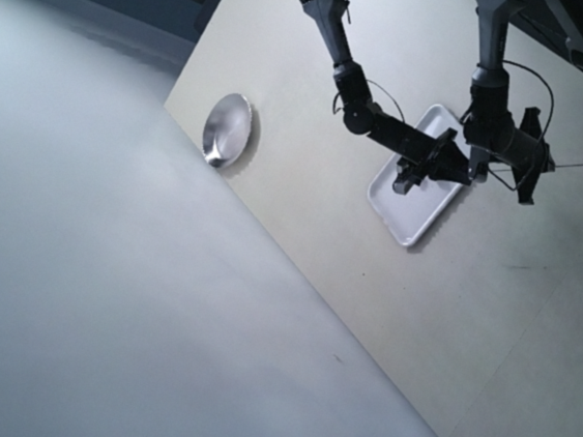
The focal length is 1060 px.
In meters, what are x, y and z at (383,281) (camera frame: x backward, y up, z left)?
(-2.189, -0.129, -0.190)

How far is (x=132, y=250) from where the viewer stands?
200.6 cm

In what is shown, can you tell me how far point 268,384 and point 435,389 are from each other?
38.0cm

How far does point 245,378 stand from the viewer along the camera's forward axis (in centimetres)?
179.4

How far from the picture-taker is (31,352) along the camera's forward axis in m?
1.51

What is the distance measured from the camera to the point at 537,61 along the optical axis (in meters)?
2.02

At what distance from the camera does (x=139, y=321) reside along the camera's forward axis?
1.77m

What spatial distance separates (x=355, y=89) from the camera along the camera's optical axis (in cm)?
194.7

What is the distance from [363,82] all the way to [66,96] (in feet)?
3.06

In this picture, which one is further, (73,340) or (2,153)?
(2,153)

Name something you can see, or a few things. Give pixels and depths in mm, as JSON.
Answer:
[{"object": "steel dish", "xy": [225, 118], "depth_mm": 2723}]

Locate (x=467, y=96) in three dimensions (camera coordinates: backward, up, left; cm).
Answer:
(-212.8, 24.4, -35.3)

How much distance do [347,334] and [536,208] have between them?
0.50 m

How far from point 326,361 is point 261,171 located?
2.229 ft

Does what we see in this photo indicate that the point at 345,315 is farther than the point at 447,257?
Yes

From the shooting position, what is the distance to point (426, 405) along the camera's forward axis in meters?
2.04

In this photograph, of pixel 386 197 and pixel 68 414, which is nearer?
pixel 68 414

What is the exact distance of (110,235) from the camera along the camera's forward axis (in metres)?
2.01
